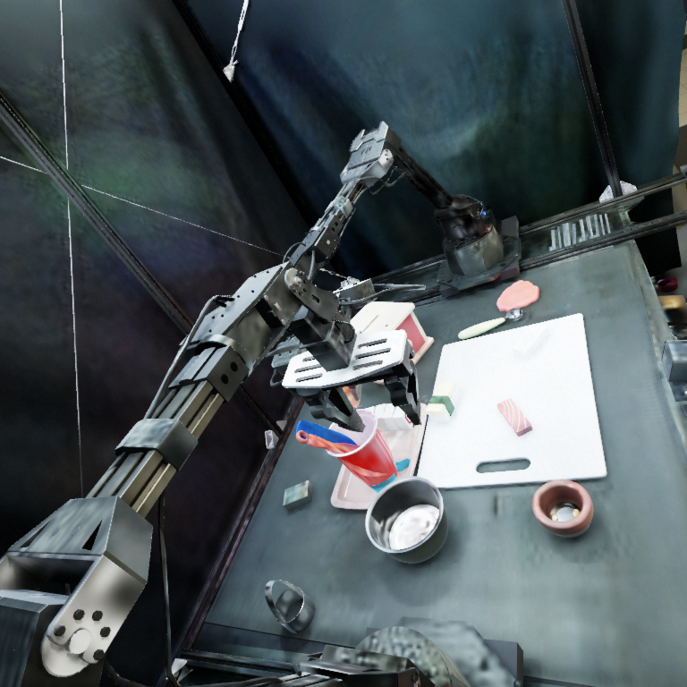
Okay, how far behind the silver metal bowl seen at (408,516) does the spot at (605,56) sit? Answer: 24.8 cm.
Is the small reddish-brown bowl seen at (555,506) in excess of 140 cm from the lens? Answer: No.
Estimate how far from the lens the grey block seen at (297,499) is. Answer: 85.6 cm.
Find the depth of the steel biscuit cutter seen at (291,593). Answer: 70.1 cm.
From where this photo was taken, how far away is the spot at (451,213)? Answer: 106.5 cm.
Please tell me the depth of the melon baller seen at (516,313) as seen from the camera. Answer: 97.1 cm.
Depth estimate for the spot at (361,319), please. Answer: 106.4 cm.
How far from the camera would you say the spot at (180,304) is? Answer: 91.3 cm.
